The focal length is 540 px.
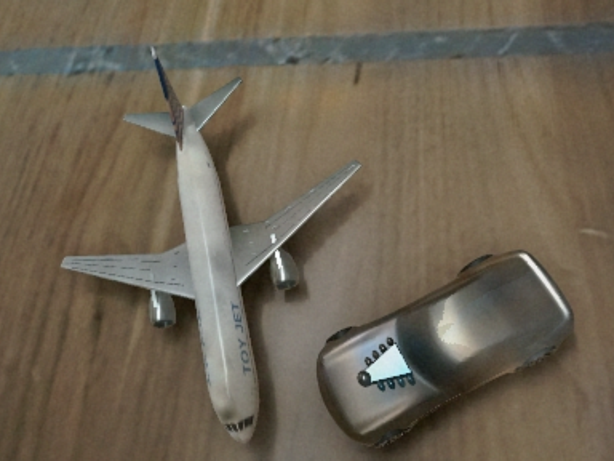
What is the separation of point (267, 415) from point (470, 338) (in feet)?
0.262

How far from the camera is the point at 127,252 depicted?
9.53 inches

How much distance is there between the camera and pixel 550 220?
211mm

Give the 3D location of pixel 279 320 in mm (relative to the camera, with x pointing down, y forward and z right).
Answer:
(36, 215, -11)

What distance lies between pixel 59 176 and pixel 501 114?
21.1cm

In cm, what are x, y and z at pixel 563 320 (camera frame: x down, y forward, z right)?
(3.0, 17.6, 8.6)

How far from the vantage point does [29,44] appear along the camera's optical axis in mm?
316

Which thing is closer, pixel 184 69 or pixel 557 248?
pixel 557 248

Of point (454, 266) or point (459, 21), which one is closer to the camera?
point (454, 266)

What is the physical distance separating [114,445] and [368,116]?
174 mm

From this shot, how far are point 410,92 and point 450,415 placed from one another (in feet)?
0.475

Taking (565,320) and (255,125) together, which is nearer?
(565,320)

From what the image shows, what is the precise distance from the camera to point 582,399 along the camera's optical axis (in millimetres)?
182

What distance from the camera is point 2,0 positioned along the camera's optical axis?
338mm

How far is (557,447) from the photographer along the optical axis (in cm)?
17.7

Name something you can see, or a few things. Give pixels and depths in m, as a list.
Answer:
- toy plane [197,264]: 0.205 m

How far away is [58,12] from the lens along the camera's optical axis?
324 millimetres

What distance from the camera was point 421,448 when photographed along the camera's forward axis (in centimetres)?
18.5
